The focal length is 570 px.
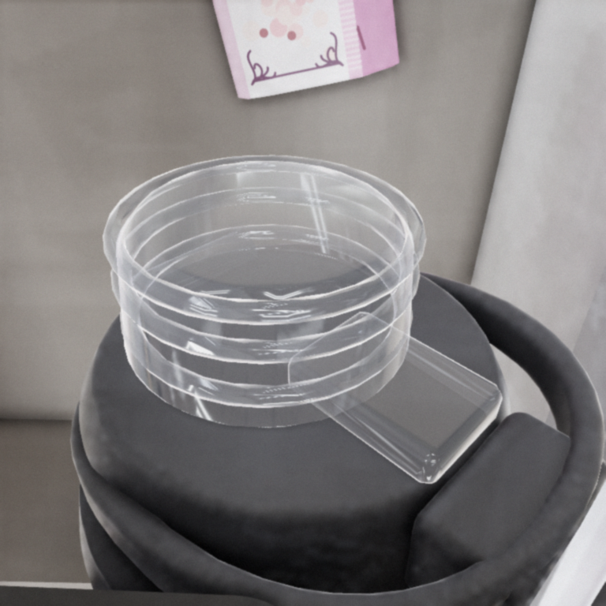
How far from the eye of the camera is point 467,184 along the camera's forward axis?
0.825 ft

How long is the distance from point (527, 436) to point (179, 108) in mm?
207

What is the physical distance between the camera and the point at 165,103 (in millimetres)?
233

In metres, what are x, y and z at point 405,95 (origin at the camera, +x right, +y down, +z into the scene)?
(0.042, -0.084, 0.230)

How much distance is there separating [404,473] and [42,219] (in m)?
0.246

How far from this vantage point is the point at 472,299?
93mm

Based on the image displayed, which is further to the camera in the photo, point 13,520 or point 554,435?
point 13,520

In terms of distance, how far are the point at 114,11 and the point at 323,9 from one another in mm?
79

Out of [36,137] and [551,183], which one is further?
[36,137]

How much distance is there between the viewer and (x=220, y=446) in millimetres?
66

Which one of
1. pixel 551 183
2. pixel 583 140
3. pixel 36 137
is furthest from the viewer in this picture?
pixel 36 137

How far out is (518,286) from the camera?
22.1 cm

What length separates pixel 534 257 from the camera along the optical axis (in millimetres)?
206

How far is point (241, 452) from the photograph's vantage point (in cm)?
6.5

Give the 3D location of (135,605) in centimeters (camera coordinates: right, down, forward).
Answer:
(-1.2, 2.1, 3.9)

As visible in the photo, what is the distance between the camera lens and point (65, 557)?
0.269m

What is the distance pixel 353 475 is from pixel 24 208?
0.246 m

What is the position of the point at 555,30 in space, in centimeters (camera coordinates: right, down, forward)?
(8.6, -9.3, 19.3)

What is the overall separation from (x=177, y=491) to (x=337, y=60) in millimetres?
193

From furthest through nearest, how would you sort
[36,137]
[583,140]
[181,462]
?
1. [36,137]
2. [583,140]
3. [181,462]

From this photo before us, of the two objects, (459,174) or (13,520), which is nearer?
(459,174)

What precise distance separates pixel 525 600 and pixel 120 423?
0.048 meters

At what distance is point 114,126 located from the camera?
238 mm
